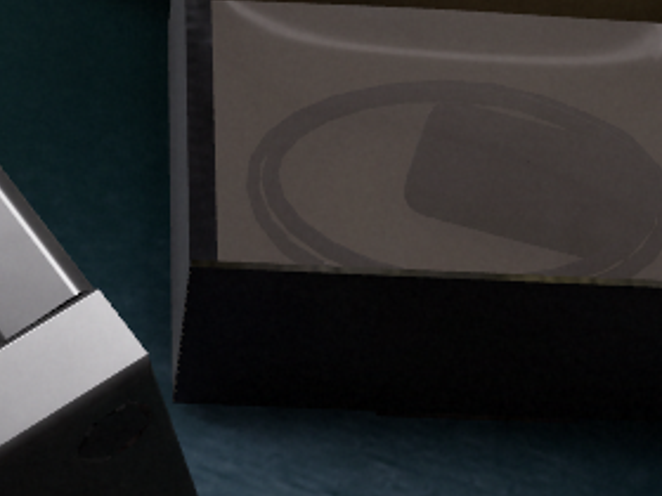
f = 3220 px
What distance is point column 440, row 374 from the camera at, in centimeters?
53.4 cm.
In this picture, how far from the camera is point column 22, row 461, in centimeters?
20.0 cm.
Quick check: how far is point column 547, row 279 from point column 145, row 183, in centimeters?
8.6 cm.
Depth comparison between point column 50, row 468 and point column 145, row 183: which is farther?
Point column 145, row 183.
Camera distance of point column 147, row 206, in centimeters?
56.5 cm.
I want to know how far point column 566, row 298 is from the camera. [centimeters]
52.0 cm.
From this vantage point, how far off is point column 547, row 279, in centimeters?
51.7 cm.
